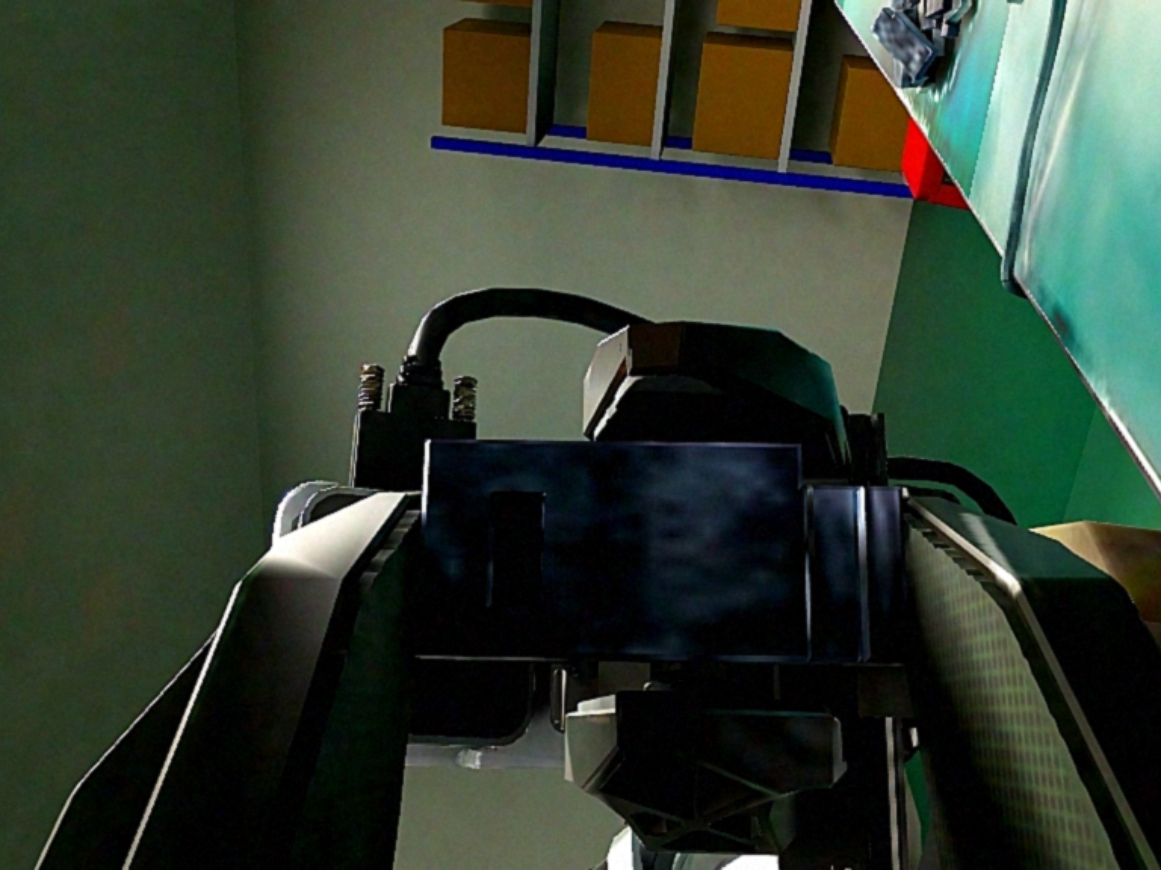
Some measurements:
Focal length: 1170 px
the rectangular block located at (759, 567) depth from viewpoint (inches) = 3.9
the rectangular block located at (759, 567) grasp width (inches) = 0.7
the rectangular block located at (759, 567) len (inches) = 1.6
